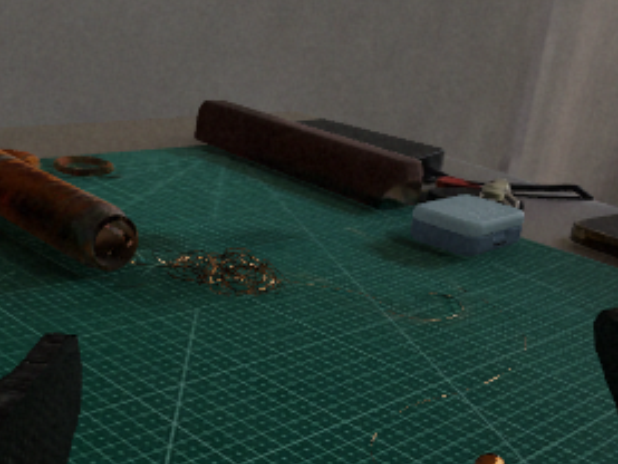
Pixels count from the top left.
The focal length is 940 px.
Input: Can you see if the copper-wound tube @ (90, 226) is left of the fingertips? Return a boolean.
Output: true
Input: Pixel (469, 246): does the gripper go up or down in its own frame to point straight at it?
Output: For pointing at pixel (469, 246), the required vertical shift in the end effector's frame is down.
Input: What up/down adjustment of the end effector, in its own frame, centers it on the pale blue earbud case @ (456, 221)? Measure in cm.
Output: For the arm to point straight at the pale blue earbud case @ (456, 221), its up/down shift in gripper coordinates is 7.8 cm down.
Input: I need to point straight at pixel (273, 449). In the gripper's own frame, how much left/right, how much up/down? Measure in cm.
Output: To center pixel (273, 449) on the tool axis, the gripper moves 0.6 cm to the left and 9.0 cm down.
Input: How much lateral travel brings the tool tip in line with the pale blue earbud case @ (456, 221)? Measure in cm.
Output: Something like 9.4 cm to the right.
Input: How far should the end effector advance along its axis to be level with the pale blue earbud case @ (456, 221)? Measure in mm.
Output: Something like 361 mm.
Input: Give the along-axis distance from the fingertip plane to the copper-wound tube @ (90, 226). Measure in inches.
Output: About 10.5 in along the axis.
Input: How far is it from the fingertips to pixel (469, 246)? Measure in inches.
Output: 15.0 in away.
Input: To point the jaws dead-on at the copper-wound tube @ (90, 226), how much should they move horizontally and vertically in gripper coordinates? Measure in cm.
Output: The gripper should go 8.5 cm to the left and 5.6 cm down.
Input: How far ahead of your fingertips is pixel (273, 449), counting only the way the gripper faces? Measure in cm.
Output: About 13.3 cm along the axis.
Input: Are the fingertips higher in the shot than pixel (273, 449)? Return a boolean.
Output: True.
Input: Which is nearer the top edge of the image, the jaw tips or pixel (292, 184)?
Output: Pixel (292, 184) is closer to the top edge than the jaw tips.
